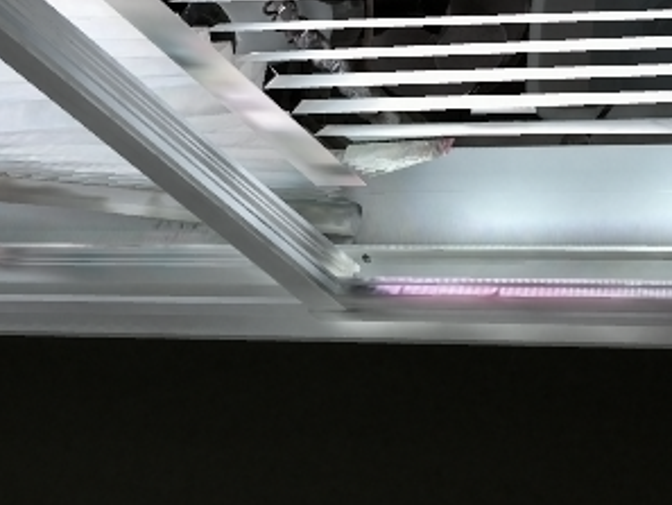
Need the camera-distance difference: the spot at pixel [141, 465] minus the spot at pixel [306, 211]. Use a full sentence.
The spot at pixel [141, 465] is farther from the camera than the spot at pixel [306, 211] by 0.50 m.
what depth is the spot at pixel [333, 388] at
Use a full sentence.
The spot at pixel [333, 388] lies at roughly 3.17 m from the camera.
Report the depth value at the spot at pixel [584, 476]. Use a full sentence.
The camera is separated from the spot at pixel [584, 476] by 3.29 m.
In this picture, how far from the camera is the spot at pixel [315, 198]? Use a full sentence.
The z-distance from the camera to the spot at pixel [315, 198] is 3.05 m.
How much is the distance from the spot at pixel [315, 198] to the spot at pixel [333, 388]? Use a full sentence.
The straight-line distance between the spot at pixel [315, 198] and the spot at pixel [333, 388] is 0.21 m.
